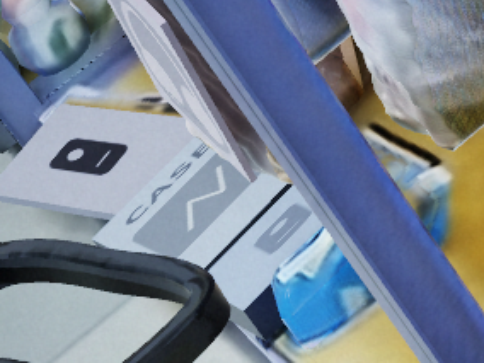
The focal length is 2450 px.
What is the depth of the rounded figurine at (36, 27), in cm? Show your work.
Real size ≈ 6.3 cm
Opposite edges: (8, 42), (78, 7)
Apparent size = √((78 - 8)² + (42 - 7)²) = 78 px
Depth = focal length · real size / apparent size = 2450 · 6.3 / 78 = 197.9 cm
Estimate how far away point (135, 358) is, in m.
1.016
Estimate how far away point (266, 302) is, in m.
1.583
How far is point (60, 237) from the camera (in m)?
1.937
